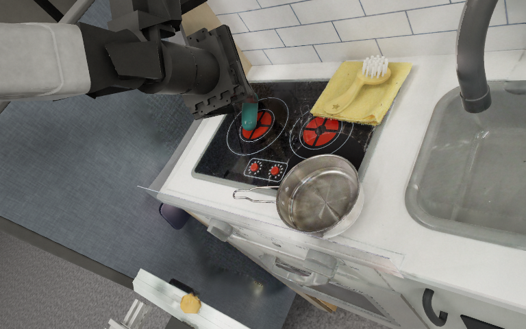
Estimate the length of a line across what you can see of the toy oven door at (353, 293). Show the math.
Physical size: about 34.0 cm
Edges: (232, 245), (425, 322)
Size in pixels = sqrt((425 - 232)^2 + (322 - 245)^2) = 208 px
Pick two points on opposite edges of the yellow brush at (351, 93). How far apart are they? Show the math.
Physical size: about 9.6 cm
Edges: (331, 114), (386, 58)
Size in pixels = sqrt((386 - 331)^2 + (114 - 58)^2) = 78 px
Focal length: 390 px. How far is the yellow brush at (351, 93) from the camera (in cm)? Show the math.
Distance = focal length * physical size / size in pixels = 390 * 9.6 / 78 = 48.0 cm
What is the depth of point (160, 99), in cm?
70.7
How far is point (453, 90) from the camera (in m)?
0.44
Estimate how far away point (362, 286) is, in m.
0.53
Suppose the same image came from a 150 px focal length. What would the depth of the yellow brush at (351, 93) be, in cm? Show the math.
Distance = focal length * physical size / size in pixels = 150 * 9.6 / 78 = 18.5 cm
